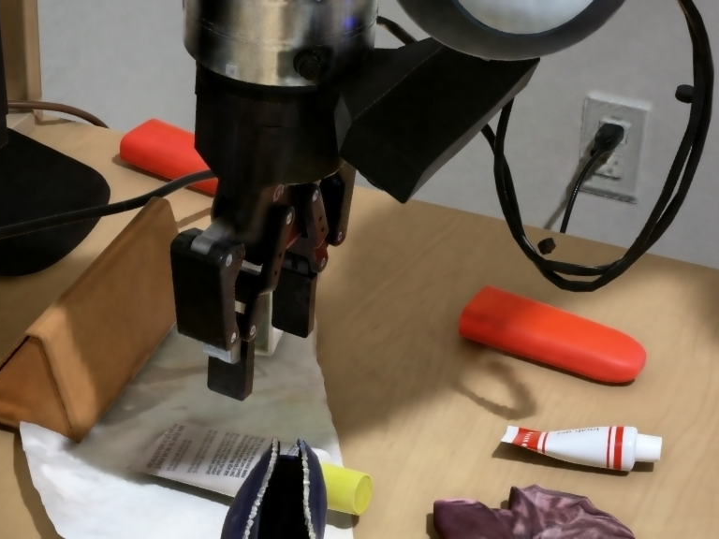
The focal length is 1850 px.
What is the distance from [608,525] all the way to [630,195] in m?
1.15

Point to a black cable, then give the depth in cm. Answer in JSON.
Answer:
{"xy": [189, 179], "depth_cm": 112.5}

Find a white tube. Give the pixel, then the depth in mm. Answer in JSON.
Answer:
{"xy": [188, 444], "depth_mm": 970}

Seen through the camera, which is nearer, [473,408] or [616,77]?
[473,408]

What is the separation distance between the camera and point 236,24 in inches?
31.44

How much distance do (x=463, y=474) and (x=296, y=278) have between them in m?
0.14

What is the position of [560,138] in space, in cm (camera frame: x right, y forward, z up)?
(22.2, 203.9, 14.5)

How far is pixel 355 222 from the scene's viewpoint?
1.21 meters

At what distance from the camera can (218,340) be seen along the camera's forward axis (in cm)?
86.2

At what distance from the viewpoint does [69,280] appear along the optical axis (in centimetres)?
112.9

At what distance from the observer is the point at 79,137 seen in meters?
1.29

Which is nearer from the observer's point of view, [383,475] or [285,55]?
[285,55]

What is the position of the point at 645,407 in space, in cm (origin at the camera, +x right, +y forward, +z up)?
(16.1, 104.2, -7.8)

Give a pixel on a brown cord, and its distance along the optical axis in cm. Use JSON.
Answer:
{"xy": [78, 113], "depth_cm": 130.3}

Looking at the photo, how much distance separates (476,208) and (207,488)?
121.1cm

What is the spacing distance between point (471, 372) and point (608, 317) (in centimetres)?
10.9

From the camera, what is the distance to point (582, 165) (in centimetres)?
204.1

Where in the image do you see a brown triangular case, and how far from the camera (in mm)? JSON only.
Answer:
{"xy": [80, 386], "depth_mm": 983}

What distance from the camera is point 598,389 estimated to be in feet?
3.46

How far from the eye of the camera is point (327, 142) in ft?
2.77

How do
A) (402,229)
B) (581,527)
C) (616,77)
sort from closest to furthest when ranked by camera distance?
(581,527), (402,229), (616,77)
